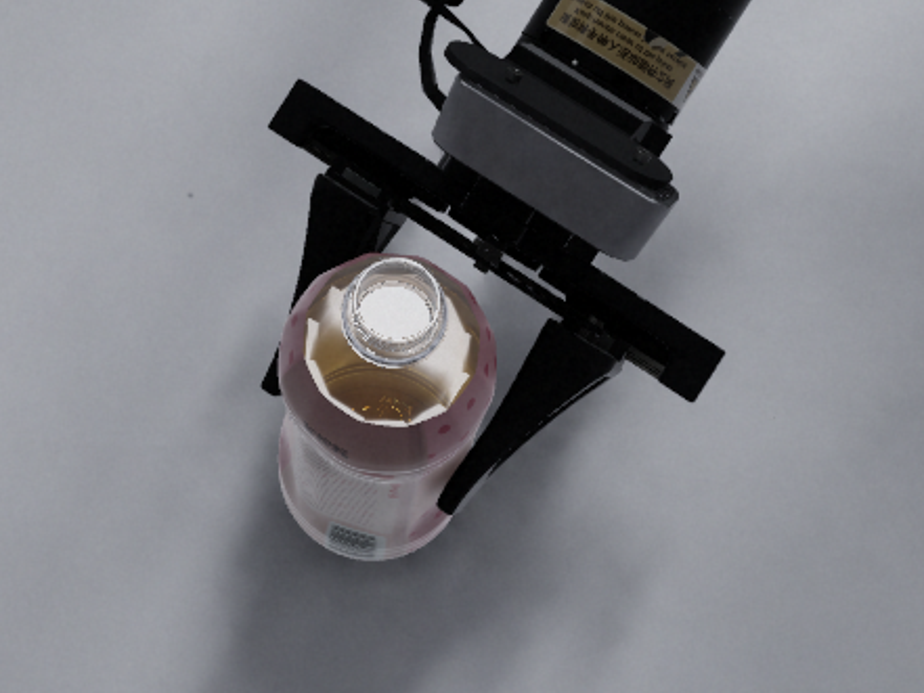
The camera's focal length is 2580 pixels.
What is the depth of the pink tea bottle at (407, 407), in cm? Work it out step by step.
Real size ≈ 6.0 cm
Opposite edges: (284, 407), (488, 407)
Size in pixels = 488 - 284 = 204 px
Distance from the camera = focal length · real size / size in pixels = 2580 · 6.0 / 204 = 75.9 cm
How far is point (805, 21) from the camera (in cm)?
100.8
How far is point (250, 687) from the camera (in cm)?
90.3
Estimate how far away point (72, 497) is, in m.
0.931
